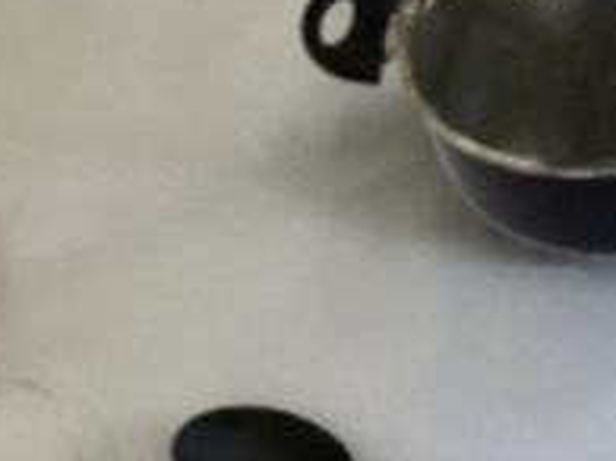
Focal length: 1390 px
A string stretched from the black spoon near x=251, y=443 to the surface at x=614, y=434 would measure 21.1 cm.
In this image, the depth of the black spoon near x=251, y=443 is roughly 82.0 cm.
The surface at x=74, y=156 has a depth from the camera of 104.1 cm.
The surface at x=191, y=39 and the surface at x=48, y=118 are 12.6 cm apart.
